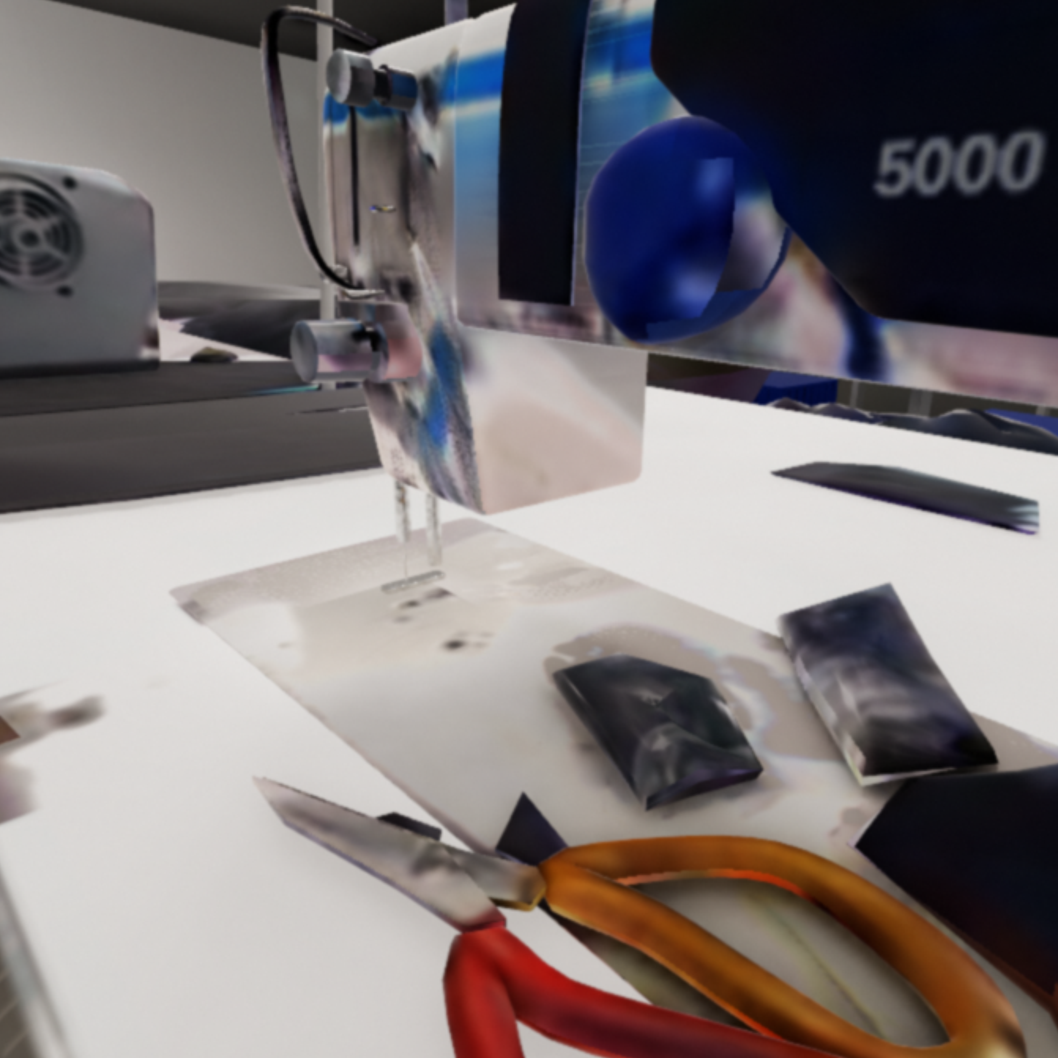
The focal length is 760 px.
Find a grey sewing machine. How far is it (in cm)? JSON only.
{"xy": [26, 275], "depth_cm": 76.4}
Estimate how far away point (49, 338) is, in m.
0.790
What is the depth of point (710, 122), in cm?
16.2
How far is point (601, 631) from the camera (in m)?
0.343
